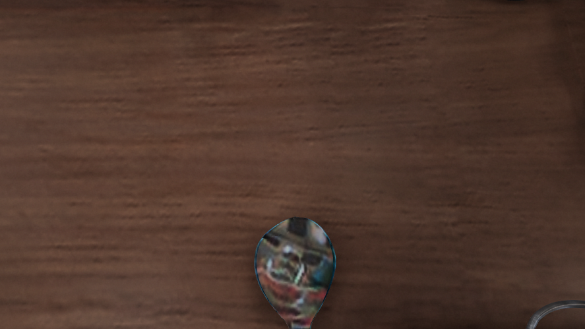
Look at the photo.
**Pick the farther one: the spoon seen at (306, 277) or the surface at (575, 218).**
surface at (575, 218)

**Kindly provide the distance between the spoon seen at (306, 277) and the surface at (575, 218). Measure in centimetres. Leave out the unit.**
12.7

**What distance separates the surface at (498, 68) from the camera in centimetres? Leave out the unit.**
19.2

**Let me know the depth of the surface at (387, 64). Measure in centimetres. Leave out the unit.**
19.3

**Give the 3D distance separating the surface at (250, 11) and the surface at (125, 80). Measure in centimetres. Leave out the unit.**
7.2

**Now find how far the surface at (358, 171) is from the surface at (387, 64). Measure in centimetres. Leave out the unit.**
5.9

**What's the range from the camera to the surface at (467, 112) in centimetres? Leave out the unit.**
18.5

